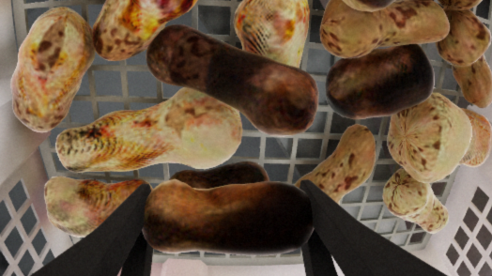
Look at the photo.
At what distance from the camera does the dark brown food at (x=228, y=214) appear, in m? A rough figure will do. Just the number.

0.09

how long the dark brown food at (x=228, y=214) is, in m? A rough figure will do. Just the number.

0.05

